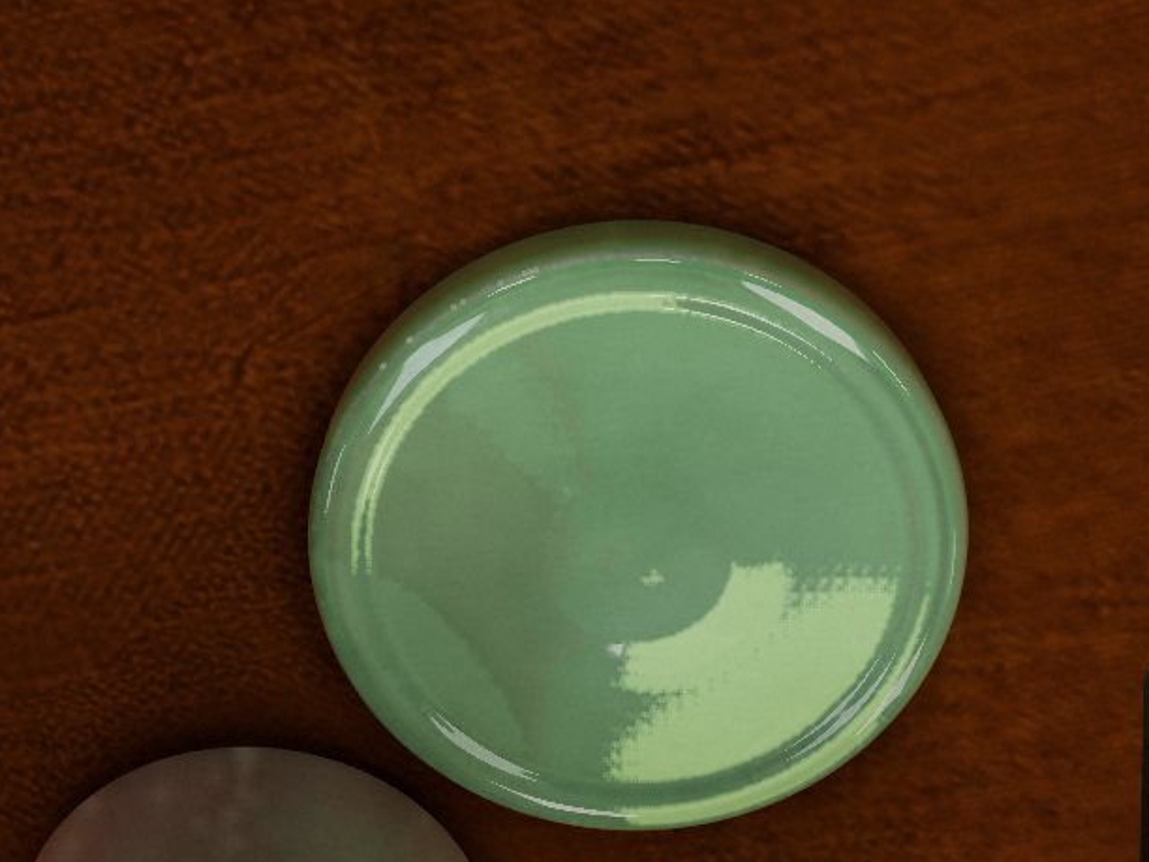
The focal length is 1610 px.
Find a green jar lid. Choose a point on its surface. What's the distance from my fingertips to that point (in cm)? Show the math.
Where the fingertips would meet: pixel (519, 732), depth ~ 12.4 cm
Green jar lid: pixel (620, 547), depth ~ 20.5 cm
Forward = object depth - fingertip depth = 20.5 - 12.4 = 8.1 cm
Right of the fingertips ~ 1.1 cm
Down from the fingertips ~ 0.2 cm
Total distance = sqrt(forward**2 + right**2 + down**2) = sqrt(8.1**2 + 1.1**2 + 0.2**2) = 8.2 cm
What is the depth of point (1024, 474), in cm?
21.3
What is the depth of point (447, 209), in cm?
20.2
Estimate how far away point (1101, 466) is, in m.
0.21
